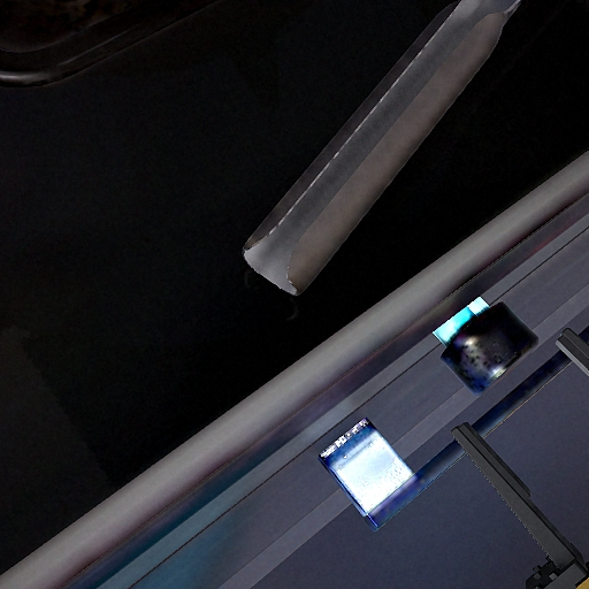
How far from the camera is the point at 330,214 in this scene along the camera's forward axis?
0.198 metres

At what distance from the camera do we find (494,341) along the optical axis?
29.1 cm

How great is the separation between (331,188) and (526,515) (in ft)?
0.550

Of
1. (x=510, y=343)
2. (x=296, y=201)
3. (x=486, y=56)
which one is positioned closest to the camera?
(x=296, y=201)

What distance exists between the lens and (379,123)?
22.6 cm

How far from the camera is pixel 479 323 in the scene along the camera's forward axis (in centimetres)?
29.5

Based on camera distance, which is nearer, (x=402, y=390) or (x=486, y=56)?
(x=486, y=56)

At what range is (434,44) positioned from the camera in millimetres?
234

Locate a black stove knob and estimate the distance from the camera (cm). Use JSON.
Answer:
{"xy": [482, 330], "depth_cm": 29.3}

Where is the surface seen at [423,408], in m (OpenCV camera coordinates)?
(0.114, 0.101, 0.586)

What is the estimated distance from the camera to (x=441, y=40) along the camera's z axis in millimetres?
235

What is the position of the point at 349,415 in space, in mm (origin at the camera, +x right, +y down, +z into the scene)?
(30, 66, 361)

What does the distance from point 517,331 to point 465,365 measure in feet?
0.088

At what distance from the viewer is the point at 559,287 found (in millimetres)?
563

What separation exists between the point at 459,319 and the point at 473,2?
0.133 meters

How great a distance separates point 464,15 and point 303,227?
0.326ft

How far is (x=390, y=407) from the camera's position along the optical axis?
0.442 meters

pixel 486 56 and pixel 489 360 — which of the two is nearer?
pixel 486 56
